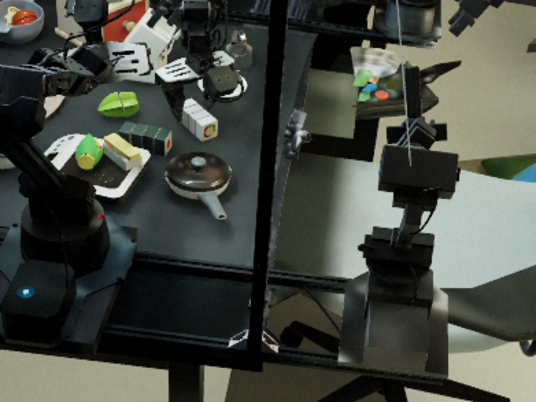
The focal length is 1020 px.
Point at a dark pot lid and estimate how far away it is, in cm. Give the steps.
Position in the image: (184, 174)
Endpoints: (166, 172), (229, 172)
Span in the image = 229 - 166 = 63 px
Physical span ≈ 11.2 cm
Distance = focal length × physical span / span in the image = 1020 × 11.2 / 63 = 181.3 cm
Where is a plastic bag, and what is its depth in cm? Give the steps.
Position in the image: (374, 58)
Endpoints: (352, 61), (400, 64)
Span in the image = √((400 - 352)² + (64 - 61)²) = 48 px
Physical span ≈ 11.6 cm
Distance = focal length × physical span / span in the image = 1020 × 11.6 / 48 = 246.5 cm
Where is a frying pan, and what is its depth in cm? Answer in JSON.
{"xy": [214, 206], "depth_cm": 174.1}
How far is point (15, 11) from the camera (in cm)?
215.7
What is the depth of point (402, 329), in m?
1.523
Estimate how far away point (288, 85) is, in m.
2.128
